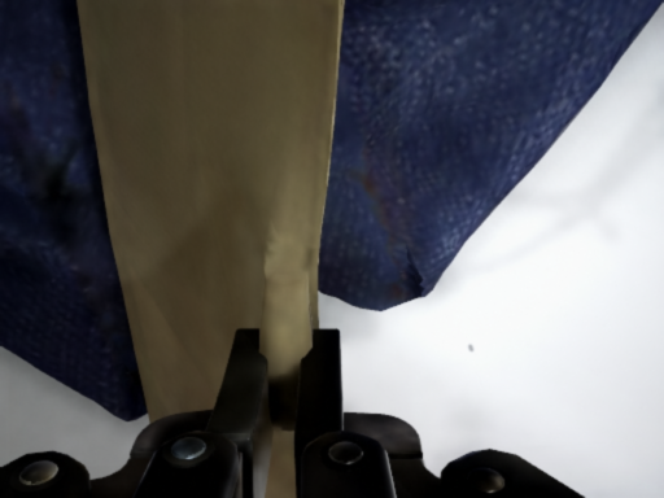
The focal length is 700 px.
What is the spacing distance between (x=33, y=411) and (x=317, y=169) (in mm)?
204

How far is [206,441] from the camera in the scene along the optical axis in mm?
96

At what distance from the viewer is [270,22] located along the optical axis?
0.437 feet

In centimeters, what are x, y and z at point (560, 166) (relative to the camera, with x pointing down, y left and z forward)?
(-2.9, -7.9, 24.2)

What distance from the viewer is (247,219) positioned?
0.144 meters

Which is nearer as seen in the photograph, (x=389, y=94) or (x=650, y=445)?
(x=389, y=94)

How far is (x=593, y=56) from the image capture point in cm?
21.2

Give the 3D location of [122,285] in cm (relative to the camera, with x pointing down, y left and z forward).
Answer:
(1.2, 6.9, 23.0)

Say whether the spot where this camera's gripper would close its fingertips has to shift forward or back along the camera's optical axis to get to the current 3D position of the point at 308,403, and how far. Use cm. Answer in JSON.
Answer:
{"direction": "back", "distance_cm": 3.0}

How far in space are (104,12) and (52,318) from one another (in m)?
0.112

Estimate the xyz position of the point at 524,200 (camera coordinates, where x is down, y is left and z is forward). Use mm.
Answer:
(-17, -68, 246)

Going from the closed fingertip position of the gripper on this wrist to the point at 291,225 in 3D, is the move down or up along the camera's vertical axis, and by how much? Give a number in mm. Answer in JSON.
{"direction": "up", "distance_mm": 30}

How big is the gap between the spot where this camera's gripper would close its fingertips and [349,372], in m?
0.133

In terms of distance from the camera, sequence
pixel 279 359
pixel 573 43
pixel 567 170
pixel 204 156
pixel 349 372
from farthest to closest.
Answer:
pixel 349 372
pixel 567 170
pixel 573 43
pixel 204 156
pixel 279 359

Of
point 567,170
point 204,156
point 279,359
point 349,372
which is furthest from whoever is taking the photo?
point 349,372

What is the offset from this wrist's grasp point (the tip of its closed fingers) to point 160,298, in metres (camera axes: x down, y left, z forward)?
(-0.010, 0.044, 0.071)

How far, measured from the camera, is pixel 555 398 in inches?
10.84

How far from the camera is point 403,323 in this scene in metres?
0.263

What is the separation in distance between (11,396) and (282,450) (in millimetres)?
142

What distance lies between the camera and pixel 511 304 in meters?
0.261

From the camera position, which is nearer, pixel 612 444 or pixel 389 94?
pixel 389 94

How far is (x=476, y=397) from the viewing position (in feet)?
0.903

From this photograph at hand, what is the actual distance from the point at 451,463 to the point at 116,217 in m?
0.151

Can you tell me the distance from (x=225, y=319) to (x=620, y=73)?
0.153 m

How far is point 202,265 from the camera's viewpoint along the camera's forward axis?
183 millimetres

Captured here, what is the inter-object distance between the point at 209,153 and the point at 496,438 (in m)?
0.183
